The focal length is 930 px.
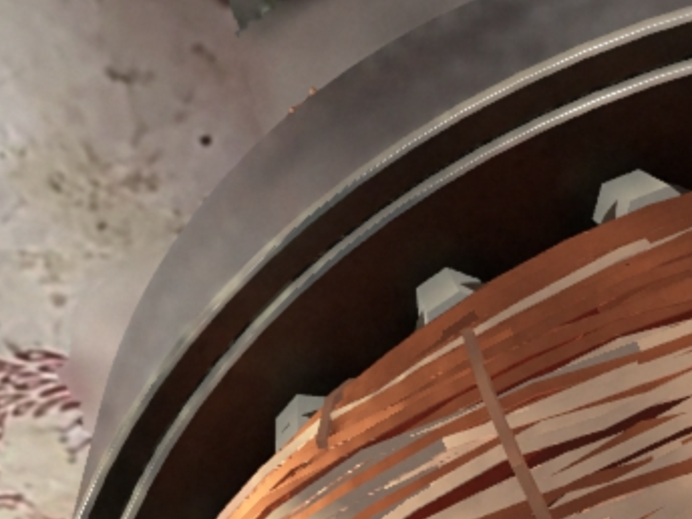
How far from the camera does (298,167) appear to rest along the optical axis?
0.07 meters

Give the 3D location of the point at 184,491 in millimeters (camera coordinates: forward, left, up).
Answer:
(72, 13, -18)

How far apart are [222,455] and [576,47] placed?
0.128 ft

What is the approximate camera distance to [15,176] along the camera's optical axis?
11.6cm

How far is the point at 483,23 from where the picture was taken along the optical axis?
79mm

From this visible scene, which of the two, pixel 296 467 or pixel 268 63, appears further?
pixel 268 63

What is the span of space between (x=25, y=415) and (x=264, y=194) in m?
0.07

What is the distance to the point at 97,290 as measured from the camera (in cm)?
12.3

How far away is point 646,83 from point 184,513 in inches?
1.83

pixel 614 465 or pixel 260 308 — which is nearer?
pixel 614 465

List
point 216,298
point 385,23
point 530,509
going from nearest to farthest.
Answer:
1. point 530,509
2. point 216,298
3. point 385,23

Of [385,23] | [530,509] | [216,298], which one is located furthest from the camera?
[385,23]

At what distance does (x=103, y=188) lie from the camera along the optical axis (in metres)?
0.12

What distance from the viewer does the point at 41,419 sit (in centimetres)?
13.0

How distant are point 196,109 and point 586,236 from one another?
2.75 inches

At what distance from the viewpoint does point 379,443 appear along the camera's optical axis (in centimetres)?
5.1

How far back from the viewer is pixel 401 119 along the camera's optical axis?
68 millimetres

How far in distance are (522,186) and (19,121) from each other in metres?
0.07

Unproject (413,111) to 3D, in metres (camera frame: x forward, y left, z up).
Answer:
(0.068, -0.005, 0.011)

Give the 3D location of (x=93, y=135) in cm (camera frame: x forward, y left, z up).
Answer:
(11.5, 3.2, 1.6)

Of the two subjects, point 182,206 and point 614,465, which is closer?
point 614,465

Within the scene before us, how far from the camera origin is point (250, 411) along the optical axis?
70 millimetres
